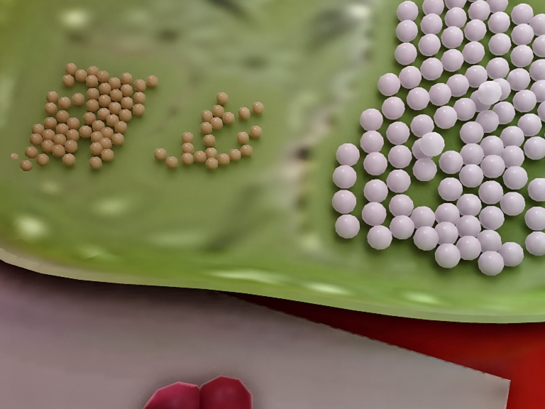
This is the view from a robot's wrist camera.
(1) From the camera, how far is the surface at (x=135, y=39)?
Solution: 7.8 inches
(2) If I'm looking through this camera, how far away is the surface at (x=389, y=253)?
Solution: 7.0 inches
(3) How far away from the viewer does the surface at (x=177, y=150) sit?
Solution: 7.3 inches
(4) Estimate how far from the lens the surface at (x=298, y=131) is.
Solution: 7.4 inches
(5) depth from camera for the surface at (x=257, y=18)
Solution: 7.9 inches
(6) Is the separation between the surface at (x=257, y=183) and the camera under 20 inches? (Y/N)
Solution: Y
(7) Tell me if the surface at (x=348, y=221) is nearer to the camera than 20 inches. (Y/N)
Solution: Y
